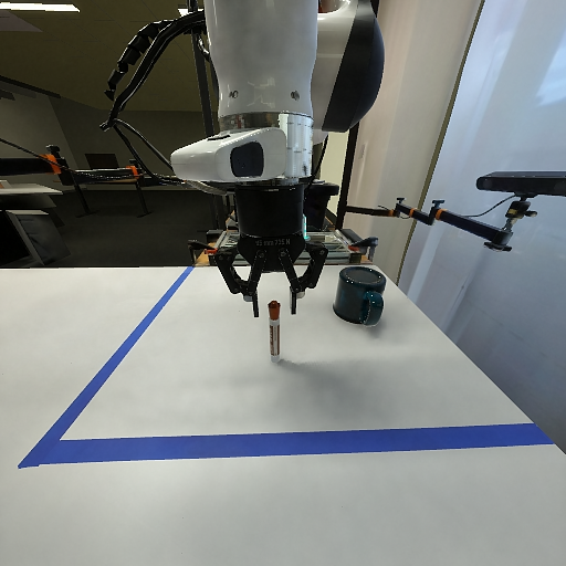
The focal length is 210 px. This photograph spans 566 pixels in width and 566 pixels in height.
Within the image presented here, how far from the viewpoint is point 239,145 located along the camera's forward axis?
0.15 m

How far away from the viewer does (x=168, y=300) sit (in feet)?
1.70

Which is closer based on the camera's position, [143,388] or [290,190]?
[290,190]

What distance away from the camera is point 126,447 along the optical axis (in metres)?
0.25

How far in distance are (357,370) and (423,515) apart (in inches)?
6.46

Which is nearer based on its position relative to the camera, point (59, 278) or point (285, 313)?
point (285, 313)

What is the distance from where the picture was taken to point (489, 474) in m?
0.23

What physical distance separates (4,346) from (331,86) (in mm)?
671

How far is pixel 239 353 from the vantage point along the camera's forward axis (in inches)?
14.80

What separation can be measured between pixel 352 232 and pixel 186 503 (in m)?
0.87

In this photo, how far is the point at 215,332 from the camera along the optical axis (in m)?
0.42

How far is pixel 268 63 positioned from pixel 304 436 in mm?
369

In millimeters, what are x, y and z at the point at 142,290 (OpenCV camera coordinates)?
(-377, 19, 559)

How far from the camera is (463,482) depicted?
225 millimetres

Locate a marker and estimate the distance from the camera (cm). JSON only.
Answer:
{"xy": [273, 337], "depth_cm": 32.9}

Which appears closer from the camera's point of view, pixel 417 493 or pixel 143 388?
pixel 417 493

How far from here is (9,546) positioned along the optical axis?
7.31 inches

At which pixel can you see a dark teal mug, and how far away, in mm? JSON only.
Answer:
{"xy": [358, 293], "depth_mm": 413}

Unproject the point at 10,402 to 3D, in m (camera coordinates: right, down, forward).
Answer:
(-0.386, 0.170, 0.296)
